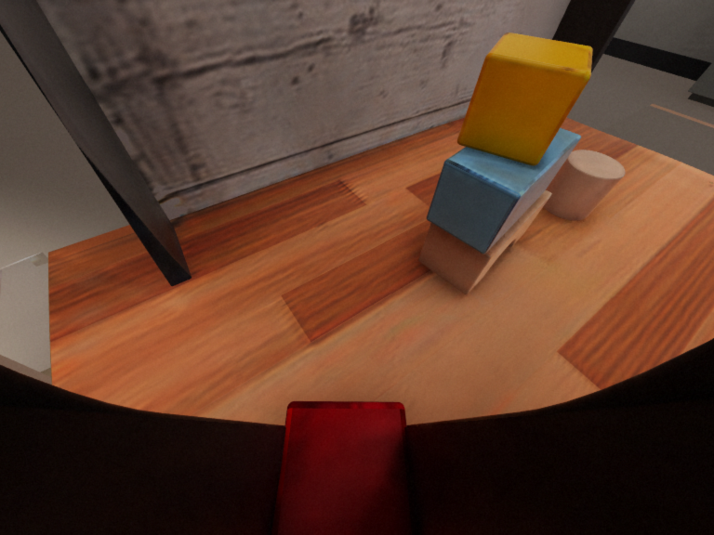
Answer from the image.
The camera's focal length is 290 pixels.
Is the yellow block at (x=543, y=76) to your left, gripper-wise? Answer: No
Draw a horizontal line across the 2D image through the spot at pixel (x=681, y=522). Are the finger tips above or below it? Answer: The finger tips appear above the spot at pixel (x=681, y=522) in the 2D image.
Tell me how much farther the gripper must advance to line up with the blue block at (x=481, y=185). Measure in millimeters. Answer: 37 mm more.
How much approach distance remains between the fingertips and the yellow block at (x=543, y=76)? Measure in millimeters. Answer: About 29 mm.
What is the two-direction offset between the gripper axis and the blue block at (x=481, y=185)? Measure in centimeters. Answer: It's 4.7 cm right and 6.9 cm up.
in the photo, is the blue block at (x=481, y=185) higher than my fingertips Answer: Yes.
